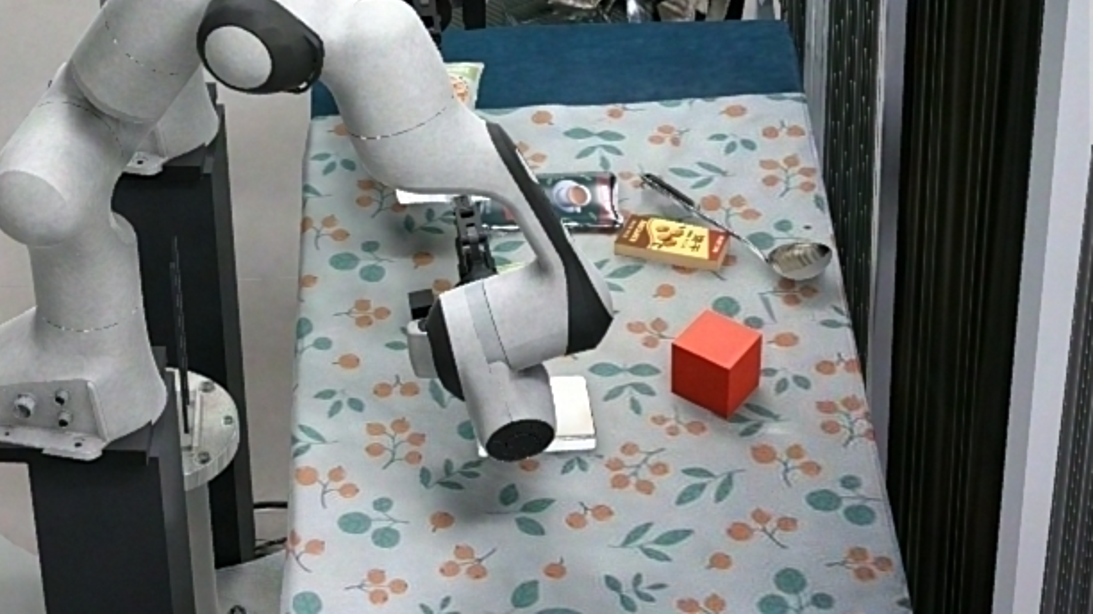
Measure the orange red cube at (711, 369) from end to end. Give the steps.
Real span ≈ 9.7 cm
Edges: (695, 404), (734, 321)
Span in the image = √((734 - 695)² + (404 - 321)²) = 92 px
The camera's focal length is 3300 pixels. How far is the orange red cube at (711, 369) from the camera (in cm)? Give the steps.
Depth = focal length · real span / span in the image = 3300 · 9.7 / 92 = 347.9 cm
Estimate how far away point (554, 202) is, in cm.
378.3
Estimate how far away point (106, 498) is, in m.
3.501
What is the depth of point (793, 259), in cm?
362.4
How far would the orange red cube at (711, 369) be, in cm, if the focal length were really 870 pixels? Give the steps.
Depth = focal length · real span / span in the image = 870 · 9.7 / 92 = 91.7 cm
